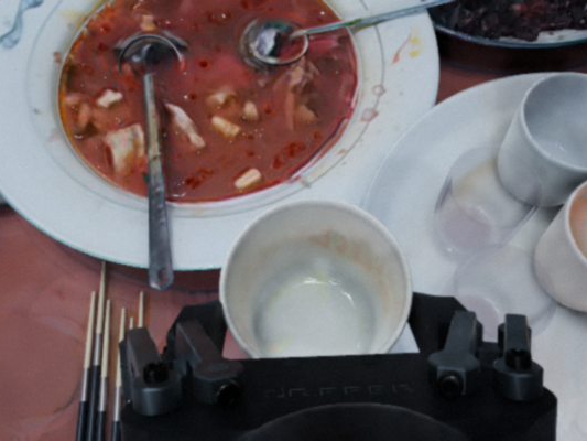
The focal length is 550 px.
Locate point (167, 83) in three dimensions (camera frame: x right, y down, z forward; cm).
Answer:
(-10.9, -11.9, 47.5)

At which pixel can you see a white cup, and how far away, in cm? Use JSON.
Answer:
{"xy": [343, 261], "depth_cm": 25.7}

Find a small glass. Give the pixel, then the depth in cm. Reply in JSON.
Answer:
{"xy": [482, 183], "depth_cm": 36.2}

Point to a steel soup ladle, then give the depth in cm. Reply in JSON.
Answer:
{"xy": [160, 239], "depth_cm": 38.1}

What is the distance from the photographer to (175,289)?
454 mm

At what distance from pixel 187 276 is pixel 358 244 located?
25.4 cm

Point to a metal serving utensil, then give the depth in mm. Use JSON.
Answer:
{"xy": [369, 17], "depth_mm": 475}

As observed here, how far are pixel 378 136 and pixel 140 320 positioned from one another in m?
0.24

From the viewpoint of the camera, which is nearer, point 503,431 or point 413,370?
point 503,431

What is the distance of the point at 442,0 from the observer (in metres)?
0.46

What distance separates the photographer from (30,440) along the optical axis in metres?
0.41

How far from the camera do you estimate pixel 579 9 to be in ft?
1.71

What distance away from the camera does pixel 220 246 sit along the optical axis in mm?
384

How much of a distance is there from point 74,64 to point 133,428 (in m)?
0.44

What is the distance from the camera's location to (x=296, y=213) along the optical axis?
0.23m

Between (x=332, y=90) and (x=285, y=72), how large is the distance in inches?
1.78

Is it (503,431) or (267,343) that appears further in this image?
(267,343)

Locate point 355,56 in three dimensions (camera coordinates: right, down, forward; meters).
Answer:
(0.055, -0.146, 0.486)

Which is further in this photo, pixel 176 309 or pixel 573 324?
pixel 176 309

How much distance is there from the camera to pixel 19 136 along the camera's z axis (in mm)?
432

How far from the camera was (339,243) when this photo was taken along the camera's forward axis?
244mm
